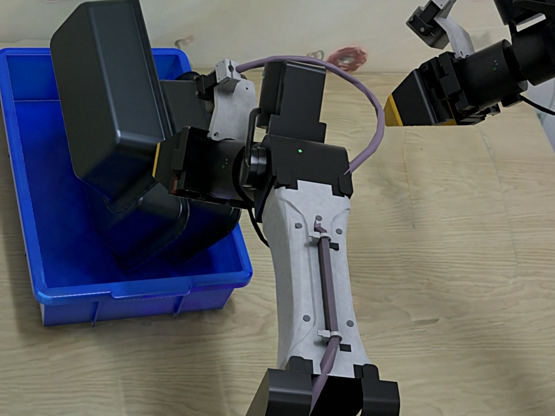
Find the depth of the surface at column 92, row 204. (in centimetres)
115.6 cm
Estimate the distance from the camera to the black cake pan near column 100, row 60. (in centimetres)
102.8 cm
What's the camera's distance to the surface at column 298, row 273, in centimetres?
70.0 cm
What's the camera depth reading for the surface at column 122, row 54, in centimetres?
104.3 cm
